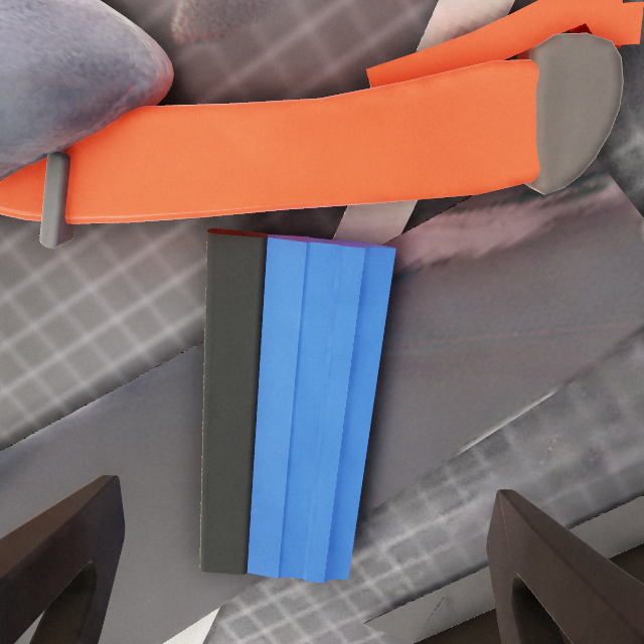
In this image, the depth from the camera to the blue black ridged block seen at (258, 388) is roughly 153 millimeters.
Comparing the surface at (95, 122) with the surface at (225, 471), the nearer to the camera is the surface at (95, 122).
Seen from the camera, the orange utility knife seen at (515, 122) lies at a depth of 117 millimeters.
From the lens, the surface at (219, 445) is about 159 millimeters away.
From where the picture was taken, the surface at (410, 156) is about 120 millimeters away.
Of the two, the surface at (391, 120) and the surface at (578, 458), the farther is the surface at (578, 458).
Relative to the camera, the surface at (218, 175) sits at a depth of 124 millimeters.
